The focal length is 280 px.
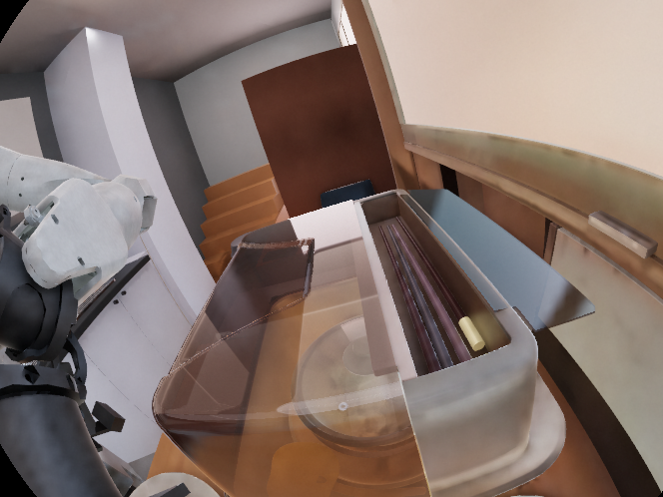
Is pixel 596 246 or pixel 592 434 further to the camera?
pixel 592 434

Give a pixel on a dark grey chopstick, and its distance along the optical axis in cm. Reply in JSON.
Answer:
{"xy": [412, 282], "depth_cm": 21.0}

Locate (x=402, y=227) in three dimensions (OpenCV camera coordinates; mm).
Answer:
(81, -24, 306)

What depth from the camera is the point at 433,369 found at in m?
0.134

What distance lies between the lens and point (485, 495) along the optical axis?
0.116 meters

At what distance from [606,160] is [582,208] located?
0.050 m

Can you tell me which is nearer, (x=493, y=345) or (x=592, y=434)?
(x=493, y=345)

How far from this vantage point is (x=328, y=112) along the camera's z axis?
4.122 ft

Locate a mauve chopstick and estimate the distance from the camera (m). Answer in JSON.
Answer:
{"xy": [457, 342], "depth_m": 0.144}

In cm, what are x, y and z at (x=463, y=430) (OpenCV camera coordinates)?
(6.2, 8.8, 10.2)

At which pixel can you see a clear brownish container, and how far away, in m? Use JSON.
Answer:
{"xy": [304, 366], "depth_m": 0.128}

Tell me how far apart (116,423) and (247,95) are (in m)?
1.402

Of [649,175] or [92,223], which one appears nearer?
[649,175]

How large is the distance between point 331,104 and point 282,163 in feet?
1.284

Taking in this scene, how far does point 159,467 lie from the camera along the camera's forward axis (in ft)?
1.071

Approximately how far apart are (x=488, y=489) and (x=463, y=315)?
13.6 cm

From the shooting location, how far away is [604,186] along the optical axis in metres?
0.121

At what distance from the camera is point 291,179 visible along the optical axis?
1.408 metres

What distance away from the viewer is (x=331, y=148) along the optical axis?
1.338 m

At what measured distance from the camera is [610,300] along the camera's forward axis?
128 mm
